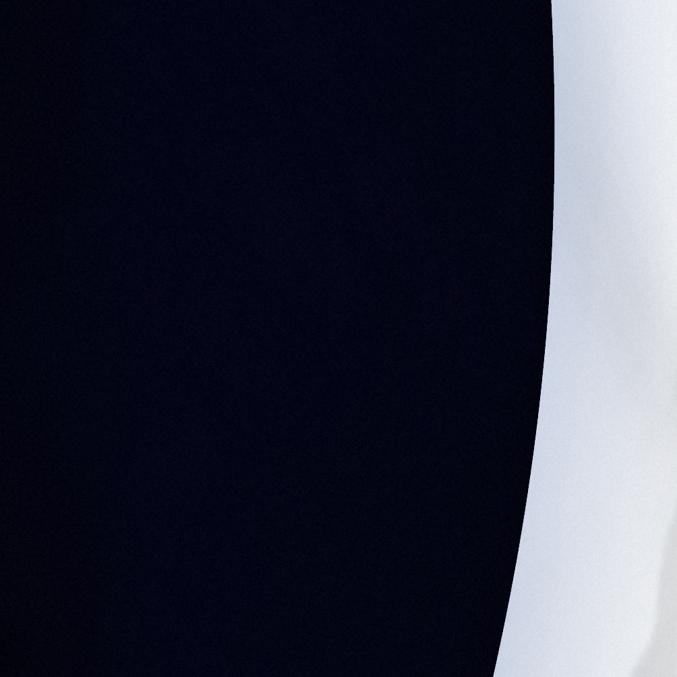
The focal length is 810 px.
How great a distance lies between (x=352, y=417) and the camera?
69mm

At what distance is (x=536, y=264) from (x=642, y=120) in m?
0.045

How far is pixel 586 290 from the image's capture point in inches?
0.77

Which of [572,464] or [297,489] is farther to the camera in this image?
[297,489]

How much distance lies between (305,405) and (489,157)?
0.084ft

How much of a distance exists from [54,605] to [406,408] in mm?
35

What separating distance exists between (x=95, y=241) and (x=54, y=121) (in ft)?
0.033

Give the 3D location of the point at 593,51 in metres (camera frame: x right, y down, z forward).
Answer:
(0.006, -0.007, 0.019)

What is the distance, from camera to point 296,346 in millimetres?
68

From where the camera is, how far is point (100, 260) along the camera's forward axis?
6.7cm

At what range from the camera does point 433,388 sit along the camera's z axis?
6.8 centimetres

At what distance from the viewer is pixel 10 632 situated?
7.1cm

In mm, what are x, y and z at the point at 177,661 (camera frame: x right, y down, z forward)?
(-14, 28, 72)

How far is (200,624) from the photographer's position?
0.234ft

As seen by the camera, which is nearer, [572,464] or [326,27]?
[572,464]

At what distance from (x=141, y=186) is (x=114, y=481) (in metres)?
0.025

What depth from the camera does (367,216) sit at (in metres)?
0.067

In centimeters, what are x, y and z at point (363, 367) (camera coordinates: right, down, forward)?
(0.2, 0.2, 6.8)

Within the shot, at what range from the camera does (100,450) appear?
0.069 metres

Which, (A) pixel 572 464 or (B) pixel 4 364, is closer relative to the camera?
(A) pixel 572 464
